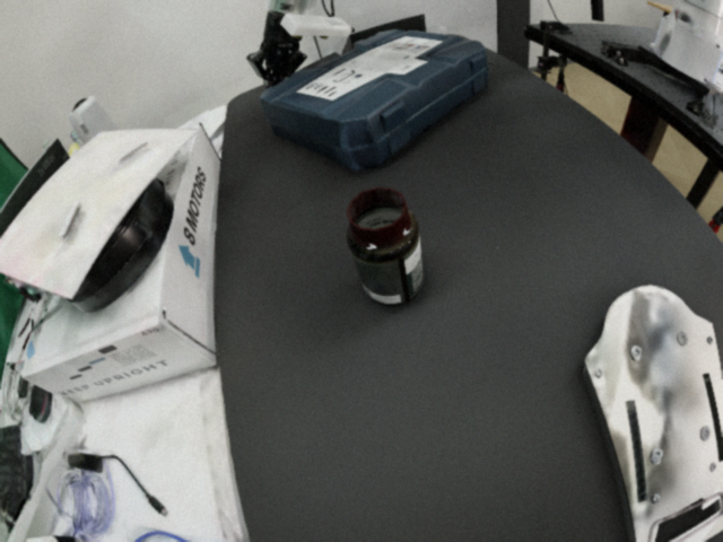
> Which is the more distant of the white flat panel at (101, 193) and the bottle at (374, 248)? Answer in a sentence.
The white flat panel, it's more distant.
> Which is nearer in depth, the silver plate at (677, 369) or the dark blue case at (402, 101)? Tell me briefly.
Should be the silver plate.
> What's the depth of pixel (217, 67) in this frame? Answer in a sentence.
That's 121.4 centimeters.
> Tell me the distance from the viewpoint to pixel (53, 276). Tell me briefly.
Depth: 22.6 centimeters.
> I need to know: is pixel (721, 244) over 10 centimeters from the camera?
yes
> Please give distance of the bottle at (374, 248) from the dark blue case at (402, 101). Tell me briefly.
approx 27.1 centimeters
> Camera-to-pixel (81, 129) range? Tell me briefly.
51.7 centimeters.
> distance from camera to pixel (133, 457)? Tell me briefly.
Depth: 30.6 centimeters.
